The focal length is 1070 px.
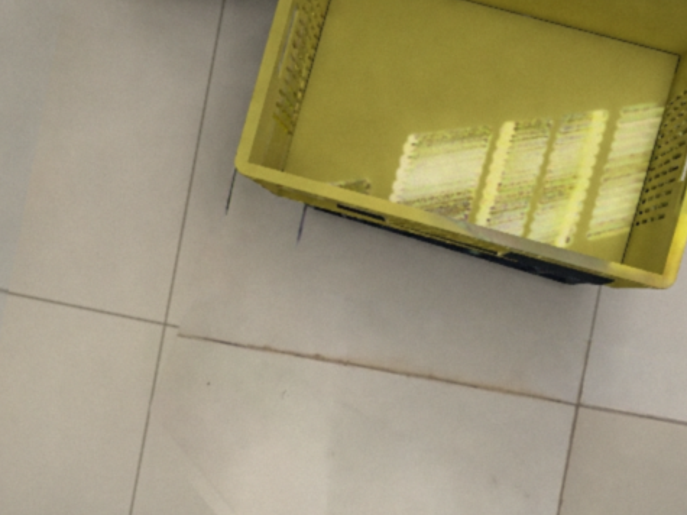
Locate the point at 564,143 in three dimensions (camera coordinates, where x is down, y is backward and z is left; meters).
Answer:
(-0.169, -1.601, -0.330)

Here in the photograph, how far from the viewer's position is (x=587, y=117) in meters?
1.60

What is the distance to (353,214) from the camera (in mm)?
1626

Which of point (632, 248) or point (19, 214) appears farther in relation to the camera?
point (19, 214)

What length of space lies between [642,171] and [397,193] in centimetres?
36.6

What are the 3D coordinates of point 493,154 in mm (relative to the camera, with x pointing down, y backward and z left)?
(-155, -1608, -226)

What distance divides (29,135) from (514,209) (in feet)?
3.06

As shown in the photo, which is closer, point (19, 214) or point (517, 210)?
point (517, 210)

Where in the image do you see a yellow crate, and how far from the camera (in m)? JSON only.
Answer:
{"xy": [518, 154], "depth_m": 1.605}

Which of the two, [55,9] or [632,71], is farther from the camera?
[55,9]

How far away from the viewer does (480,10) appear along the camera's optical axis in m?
1.61

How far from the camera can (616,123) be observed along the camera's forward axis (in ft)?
5.24

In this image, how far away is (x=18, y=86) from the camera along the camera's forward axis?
6.532 feet

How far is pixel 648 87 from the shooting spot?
5.229ft

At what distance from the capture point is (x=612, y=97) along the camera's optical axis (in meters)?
1.60

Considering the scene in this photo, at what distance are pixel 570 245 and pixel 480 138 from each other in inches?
8.21

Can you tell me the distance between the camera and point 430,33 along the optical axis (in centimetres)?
161.9

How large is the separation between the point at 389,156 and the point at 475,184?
135 mm
